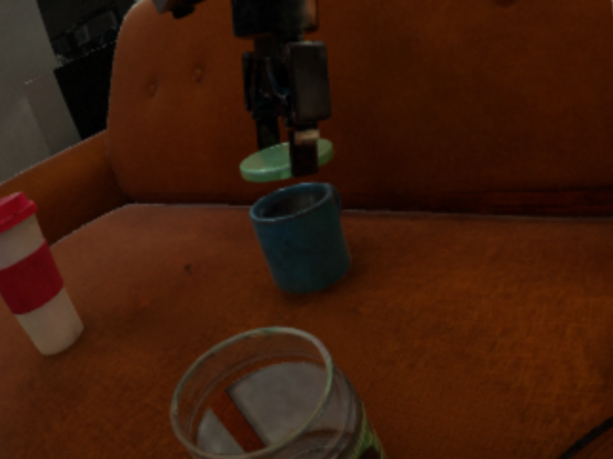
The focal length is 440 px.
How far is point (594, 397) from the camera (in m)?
0.216
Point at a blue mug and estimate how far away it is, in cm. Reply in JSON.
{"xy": [305, 258], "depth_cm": 38.5}
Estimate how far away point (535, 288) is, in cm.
32.6
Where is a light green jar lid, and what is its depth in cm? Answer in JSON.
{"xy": [278, 162], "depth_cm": 35.8}
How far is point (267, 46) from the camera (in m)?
0.348
